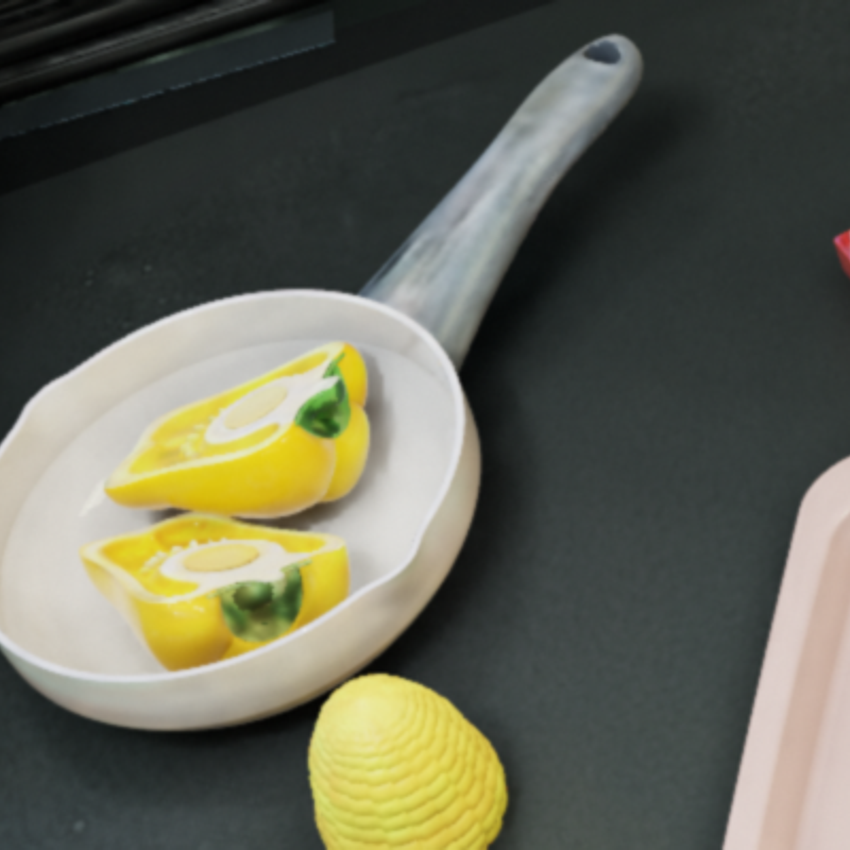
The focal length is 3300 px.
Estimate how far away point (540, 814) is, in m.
0.665
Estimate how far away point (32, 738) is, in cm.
72.2
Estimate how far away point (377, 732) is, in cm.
64.4
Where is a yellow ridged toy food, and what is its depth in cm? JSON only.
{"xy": [375, 770], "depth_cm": 64.5}
